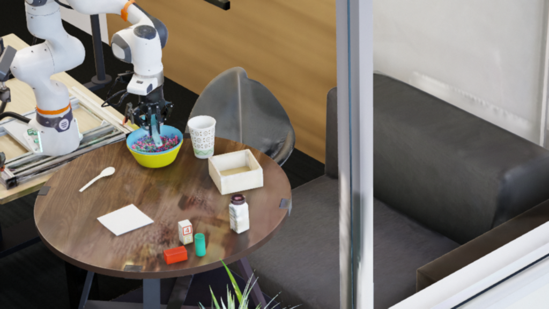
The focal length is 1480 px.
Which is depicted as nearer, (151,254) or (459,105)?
(151,254)

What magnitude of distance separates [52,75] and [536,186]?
1852 millimetres

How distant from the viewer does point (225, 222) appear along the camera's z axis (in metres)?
4.270

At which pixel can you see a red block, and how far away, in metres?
(182,255), 4.101 metres

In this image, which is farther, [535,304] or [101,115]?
[101,115]

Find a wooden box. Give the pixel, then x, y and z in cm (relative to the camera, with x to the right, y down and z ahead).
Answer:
[239, 164], at (-10.7, 3.0, 451.6)

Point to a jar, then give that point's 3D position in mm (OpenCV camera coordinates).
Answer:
(239, 222), at (-98, 194, 4199)

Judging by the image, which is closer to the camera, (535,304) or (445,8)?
(535,304)

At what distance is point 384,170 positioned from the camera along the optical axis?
5446 mm

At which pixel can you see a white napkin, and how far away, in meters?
[134, 220], 4.292 meters

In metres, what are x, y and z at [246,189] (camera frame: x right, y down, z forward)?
(-0.084, 0.103, 4.415)

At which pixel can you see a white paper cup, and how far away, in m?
[201,131], 4.522 m

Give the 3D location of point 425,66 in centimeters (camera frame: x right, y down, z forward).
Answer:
(59.7, -34.7, 584.1)

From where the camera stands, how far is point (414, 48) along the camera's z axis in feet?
19.212

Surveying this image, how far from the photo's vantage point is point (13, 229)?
235.98 inches

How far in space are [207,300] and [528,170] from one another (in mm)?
1212

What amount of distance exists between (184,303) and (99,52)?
4.007ft

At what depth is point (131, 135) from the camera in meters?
4.589

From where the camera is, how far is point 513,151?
5.116m

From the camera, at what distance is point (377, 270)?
511.5cm

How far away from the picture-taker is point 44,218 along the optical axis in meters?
4.330

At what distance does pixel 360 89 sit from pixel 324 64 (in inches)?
112.48

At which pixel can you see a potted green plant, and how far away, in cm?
(243, 301), 375.3 cm
